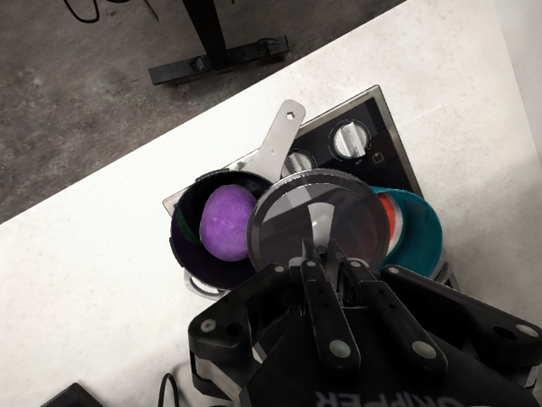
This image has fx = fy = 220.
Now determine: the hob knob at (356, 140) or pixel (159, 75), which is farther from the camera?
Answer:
pixel (159, 75)
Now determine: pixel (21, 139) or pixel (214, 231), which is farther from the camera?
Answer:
pixel (21, 139)
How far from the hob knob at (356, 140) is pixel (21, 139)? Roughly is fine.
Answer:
about 154 cm
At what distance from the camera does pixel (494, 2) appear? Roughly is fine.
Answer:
about 26 cm
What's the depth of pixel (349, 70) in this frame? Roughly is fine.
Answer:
about 27 cm
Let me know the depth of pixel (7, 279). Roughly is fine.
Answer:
about 28 cm
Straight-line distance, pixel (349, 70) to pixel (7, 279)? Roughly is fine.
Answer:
about 50 cm
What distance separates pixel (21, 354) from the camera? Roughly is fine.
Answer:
about 30 cm
